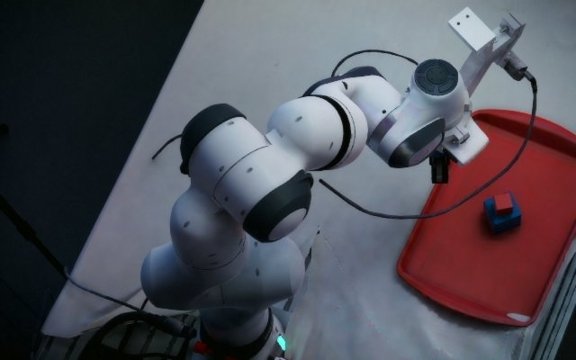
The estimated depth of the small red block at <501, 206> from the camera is 3.61 m.
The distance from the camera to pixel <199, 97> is 3.84 m.
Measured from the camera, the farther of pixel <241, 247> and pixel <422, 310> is pixel <422, 310>.
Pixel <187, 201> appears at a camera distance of 3.04 m.
